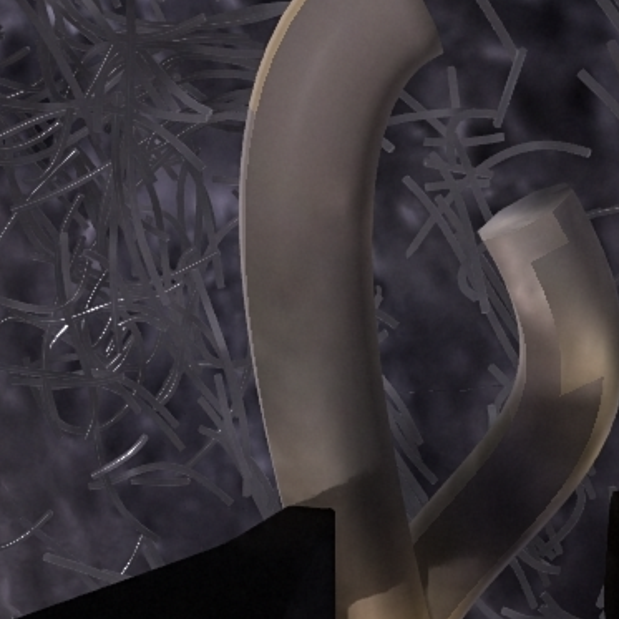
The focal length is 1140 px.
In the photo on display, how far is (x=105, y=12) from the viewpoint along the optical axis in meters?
0.249

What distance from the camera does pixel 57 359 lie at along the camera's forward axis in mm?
294

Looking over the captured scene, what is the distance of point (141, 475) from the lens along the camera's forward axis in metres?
0.305

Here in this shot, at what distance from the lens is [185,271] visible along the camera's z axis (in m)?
0.277

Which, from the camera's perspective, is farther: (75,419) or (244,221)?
(75,419)

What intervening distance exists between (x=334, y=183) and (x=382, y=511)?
32 millimetres

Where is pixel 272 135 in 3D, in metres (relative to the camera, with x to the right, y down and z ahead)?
(-0.003, -0.014, 0.093)

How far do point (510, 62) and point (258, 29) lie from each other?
0.060m

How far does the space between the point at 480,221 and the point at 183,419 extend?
0.310 feet

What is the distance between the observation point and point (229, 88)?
10.70 inches

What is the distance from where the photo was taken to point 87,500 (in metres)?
0.314

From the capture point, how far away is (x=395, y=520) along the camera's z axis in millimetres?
108

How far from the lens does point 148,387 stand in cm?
29.9

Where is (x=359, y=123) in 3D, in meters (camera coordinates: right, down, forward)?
(0.004, -0.015, 0.092)

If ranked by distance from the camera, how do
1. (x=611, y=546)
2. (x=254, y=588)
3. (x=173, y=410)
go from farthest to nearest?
(x=173, y=410), (x=611, y=546), (x=254, y=588)

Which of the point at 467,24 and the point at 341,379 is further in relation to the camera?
the point at 467,24

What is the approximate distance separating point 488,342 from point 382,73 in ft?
0.592
